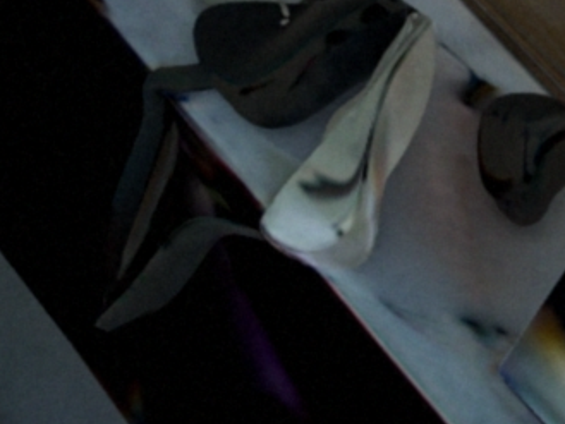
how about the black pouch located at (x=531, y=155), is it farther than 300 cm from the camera No.
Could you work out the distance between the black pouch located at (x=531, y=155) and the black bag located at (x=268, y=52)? 27 cm.
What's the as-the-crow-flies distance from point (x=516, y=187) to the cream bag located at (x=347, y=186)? 18 cm.
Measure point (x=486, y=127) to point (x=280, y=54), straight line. 24 cm.
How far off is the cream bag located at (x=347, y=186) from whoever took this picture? 189 cm.
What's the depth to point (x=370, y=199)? 188 cm.
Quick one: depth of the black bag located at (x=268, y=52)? 197 cm.
